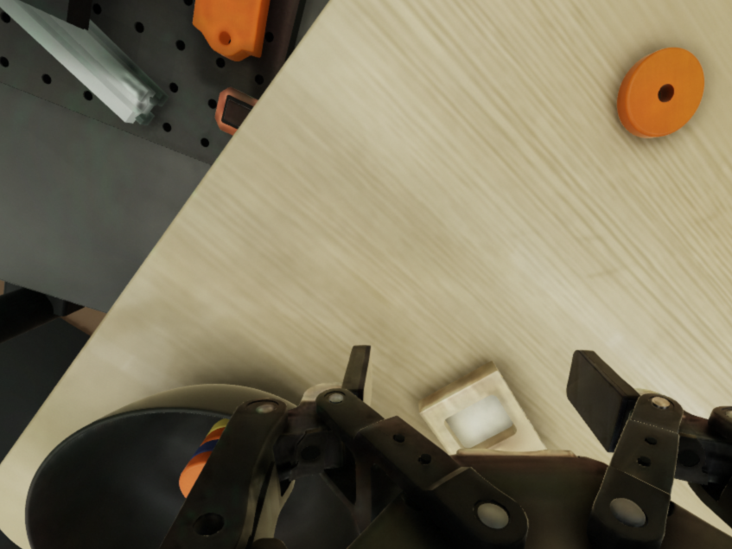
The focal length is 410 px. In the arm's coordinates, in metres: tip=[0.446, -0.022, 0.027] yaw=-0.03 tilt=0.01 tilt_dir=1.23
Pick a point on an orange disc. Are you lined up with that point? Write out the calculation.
Orange disc: pixel (655, 73)
Spot straight below the gripper: (447, 306)
Gap right in the image ≈ 0.088 m
Gap up in the image ≈ 0.118 m
Image right, in the arm's axes = (cos(yaw), sin(yaw)) = (cos(-0.03), sin(-0.03)) = (1.000, -0.030)
Image up, in the arm's axes = (-sin(yaw), cos(yaw)) = (0.030, 1.000)
Move = gap right × image right + gap up × image up = 0.088 × (1.000, -0.030) + 0.118 × (0.030, 1.000) = (0.092, 0.115) m
Target = tip + move = (0.446, -0.022) + (0.092, 0.115) = (0.538, 0.093) m
Distance to move = √(0.092² + 0.115²) = 0.147 m
Lined up (within 0.02 m)? 0.147 ≥ 0.02, so no
